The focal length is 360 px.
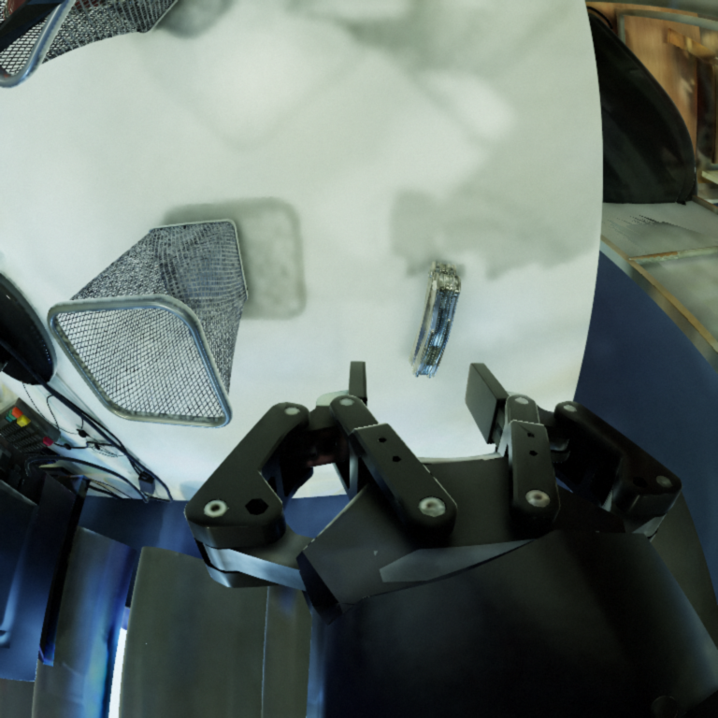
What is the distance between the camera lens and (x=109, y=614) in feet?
1.392

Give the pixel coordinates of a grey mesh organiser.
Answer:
(146, 26)

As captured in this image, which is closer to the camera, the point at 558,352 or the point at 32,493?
the point at 558,352

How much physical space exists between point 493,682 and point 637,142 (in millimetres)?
851

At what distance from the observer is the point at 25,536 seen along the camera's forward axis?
28.3 cm

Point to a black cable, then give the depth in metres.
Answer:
(108,470), 0.447 metres

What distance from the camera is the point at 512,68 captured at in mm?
143

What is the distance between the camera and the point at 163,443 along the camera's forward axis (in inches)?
18.09

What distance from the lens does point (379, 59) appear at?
14.7cm

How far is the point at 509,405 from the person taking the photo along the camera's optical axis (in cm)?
12.1

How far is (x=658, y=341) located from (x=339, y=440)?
28.01 inches

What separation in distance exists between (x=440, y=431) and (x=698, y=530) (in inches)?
17.03

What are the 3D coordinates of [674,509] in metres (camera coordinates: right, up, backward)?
(0.317, -0.152, -0.240)

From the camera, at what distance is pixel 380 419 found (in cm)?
39.0

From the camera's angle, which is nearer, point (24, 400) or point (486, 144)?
point (486, 144)

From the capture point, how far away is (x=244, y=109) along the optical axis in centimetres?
16.7

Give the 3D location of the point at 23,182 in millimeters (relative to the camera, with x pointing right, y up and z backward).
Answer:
(-271, 143, -175)

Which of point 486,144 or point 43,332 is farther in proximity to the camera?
point 43,332

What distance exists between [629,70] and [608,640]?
0.949 meters
